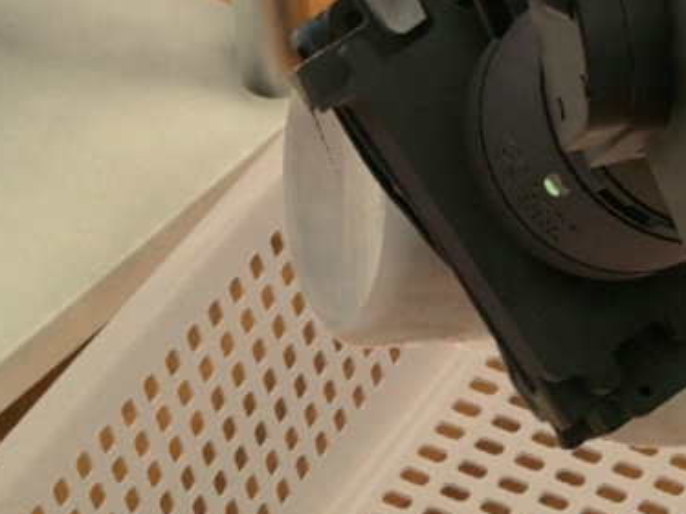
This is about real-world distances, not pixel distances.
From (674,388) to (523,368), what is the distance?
0.030 metres

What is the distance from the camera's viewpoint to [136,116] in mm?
1004

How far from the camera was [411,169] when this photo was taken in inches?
23.61

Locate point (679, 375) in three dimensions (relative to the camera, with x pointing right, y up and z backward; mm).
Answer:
(66, -23, -613)

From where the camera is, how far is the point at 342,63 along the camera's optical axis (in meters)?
0.602

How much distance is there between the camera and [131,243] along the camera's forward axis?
37.84 inches

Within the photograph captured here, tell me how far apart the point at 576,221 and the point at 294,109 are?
7.23 inches

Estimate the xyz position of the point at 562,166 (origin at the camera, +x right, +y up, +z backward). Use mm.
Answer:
(39, 16, -559)

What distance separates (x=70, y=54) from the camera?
1030 millimetres

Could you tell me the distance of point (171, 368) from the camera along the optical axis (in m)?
1.012

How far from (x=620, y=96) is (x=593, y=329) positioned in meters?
0.162

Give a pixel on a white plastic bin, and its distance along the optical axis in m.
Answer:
(160, 301), 0.880 m

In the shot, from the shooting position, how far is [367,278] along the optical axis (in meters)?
0.709

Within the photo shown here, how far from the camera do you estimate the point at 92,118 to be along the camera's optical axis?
1.005m
